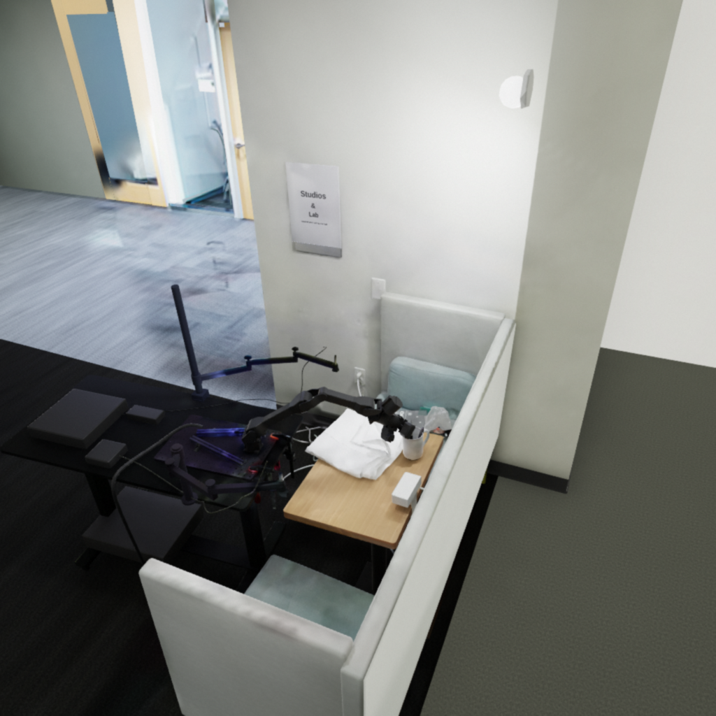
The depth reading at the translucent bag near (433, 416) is 3.03 m.
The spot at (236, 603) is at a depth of 1.55 m.
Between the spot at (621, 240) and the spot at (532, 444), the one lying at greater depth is the spot at (532, 444).
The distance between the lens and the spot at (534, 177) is 2.54 m.
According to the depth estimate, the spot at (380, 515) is 2.25 m from the camera.
